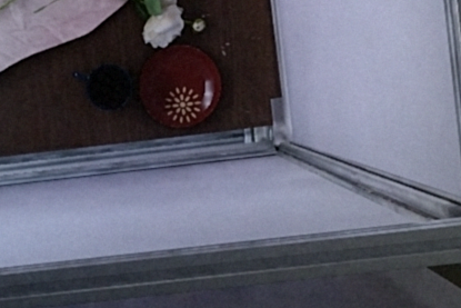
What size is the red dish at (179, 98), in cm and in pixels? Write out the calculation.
Physical size ≈ 15.7 cm
Edge pixels: (139, 86), (221, 86)
Size in pixels = 221 − 139 = 82 px
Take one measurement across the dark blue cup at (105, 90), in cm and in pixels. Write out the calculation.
Physical size ≈ 8.9 cm
Edge pixels: (99, 65), (110, 111)
Size in pixels = √((110 − 99)² + (111 − 65)²) = 47 px
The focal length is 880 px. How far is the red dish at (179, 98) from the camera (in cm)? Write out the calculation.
Depth = focal length × physical size / size in pixels = 880 × 15.7 / 82 = 168.5 cm
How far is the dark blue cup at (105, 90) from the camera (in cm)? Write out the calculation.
Depth = focal length × physical size / size in pixels = 880 × 8.9 / 47 = 166.6 cm
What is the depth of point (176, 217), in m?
1.076
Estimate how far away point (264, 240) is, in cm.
69.5
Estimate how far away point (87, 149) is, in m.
1.756
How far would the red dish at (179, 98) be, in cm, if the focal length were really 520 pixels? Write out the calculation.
Depth = focal length × physical size / size in pixels = 520 × 15.7 / 82 = 99.6 cm
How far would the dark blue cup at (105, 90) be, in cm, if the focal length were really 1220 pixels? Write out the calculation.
Depth = focal length × physical size / size in pixels = 1220 × 8.9 / 47 = 231.0 cm
